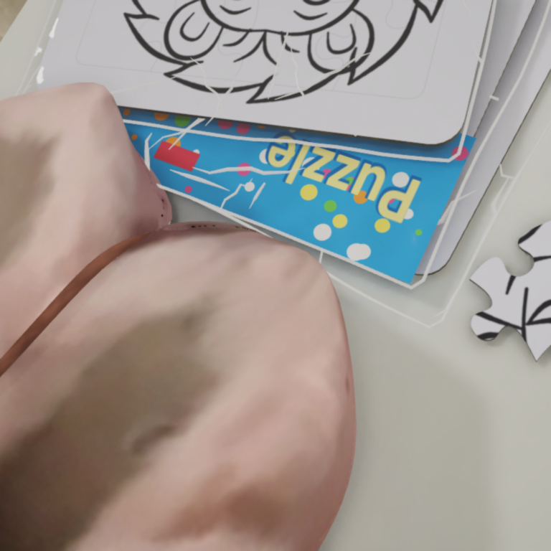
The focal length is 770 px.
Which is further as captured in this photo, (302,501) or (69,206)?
(69,206)

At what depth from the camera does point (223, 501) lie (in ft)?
0.54

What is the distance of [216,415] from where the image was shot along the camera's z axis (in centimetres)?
17.5

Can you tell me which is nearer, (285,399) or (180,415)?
(285,399)

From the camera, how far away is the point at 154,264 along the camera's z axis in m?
0.20

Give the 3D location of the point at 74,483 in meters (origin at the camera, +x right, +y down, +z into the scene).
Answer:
(-0.050, 0.052, 0.191)

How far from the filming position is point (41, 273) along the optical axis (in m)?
0.21

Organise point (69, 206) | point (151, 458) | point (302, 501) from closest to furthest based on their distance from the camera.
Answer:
point (302, 501)
point (151, 458)
point (69, 206)

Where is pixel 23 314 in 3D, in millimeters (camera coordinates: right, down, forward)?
(-69, 11, 211)

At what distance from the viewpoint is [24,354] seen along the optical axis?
0.22 metres

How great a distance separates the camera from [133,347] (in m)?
0.20

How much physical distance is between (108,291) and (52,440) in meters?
0.04

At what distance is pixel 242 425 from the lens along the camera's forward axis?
6.59 inches

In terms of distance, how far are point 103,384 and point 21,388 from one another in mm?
27

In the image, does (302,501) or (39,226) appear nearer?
(302,501)

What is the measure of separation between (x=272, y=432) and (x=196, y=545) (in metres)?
0.03

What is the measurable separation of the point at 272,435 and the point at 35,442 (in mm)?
76

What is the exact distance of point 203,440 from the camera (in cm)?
17.4

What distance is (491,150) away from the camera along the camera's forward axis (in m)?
0.21

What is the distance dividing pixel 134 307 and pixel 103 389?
23 mm

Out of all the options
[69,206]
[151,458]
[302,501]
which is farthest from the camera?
[69,206]

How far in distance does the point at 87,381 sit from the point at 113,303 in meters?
0.02

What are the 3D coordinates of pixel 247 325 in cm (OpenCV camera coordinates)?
(-0.6, 1.1, 17.3)
